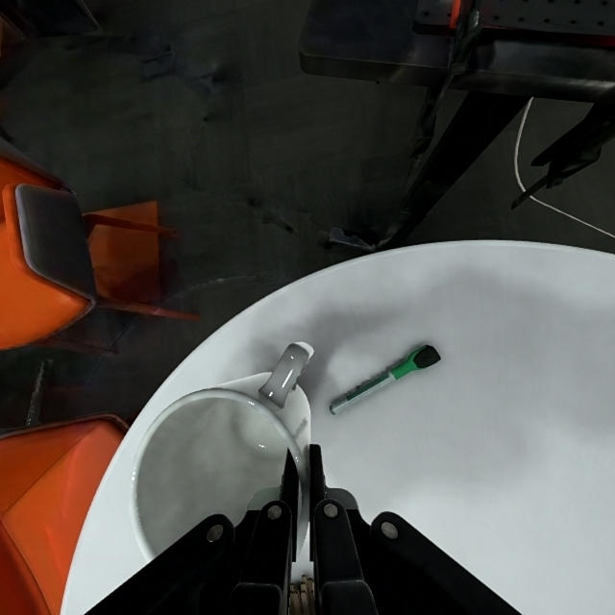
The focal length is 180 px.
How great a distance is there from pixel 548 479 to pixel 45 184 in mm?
1313

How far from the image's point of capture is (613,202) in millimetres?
859

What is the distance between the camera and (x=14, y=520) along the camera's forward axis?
0.533 m

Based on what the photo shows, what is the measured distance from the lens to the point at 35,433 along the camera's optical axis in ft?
1.454

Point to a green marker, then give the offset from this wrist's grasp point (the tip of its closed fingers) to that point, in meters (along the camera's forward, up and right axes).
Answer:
(357,393), offset (0.082, 0.002, 0.054)

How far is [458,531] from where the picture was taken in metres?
0.176

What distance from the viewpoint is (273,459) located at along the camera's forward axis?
159mm

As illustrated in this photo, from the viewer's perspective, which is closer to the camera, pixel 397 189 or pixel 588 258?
pixel 588 258

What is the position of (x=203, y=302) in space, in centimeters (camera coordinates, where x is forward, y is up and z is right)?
(102.5, 2.9, -58.1)

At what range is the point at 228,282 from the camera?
1021mm

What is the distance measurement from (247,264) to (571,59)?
3.370ft

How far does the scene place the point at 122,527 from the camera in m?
0.209

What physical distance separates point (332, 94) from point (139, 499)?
165.7 cm

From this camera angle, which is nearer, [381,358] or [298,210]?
[381,358]

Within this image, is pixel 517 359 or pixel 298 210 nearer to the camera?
pixel 517 359

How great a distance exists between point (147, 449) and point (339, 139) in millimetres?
1403

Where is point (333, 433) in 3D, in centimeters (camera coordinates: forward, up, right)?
(19.6, -13.5, 2.8)

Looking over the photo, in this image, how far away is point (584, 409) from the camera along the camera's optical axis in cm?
17.6
